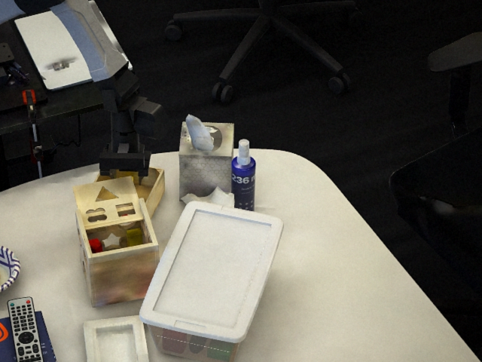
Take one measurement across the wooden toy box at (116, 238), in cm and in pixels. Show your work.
Actual span: about 25.6 cm
Opposite edges: (106, 180), (127, 300)
Span in pixels = sqrt((127 - 106)^2 + (300 - 180)^2) = 122 px
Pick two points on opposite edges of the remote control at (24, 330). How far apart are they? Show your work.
Actual span: about 4.9 cm
Opposite edges: (12, 333), (37, 328)
Span in pixels = sqrt((37 - 12)^2 + (333 - 328)^2) = 25 px
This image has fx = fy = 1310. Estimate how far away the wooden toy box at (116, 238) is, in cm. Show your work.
Depth = focal length * actual span / span in pixels = 1310 * 25.6 / 122 = 274.9 cm
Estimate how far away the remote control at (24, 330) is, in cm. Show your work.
Depth = focal length * actual span / span in pixels = 1310 * 4.9 / 25 = 256.8 cm
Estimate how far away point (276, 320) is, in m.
2.566
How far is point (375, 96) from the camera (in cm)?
430.1
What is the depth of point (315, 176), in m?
2.884
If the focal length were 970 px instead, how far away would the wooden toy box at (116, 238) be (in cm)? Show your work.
Depth = focal length * actual span / span in pixels = 970 * 25.6 / 122 = 203.5 cm
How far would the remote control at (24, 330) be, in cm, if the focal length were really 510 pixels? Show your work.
Depth = focal length * actual span / span in pixels = 510 * 4.9 / 25 = 100.0 cm
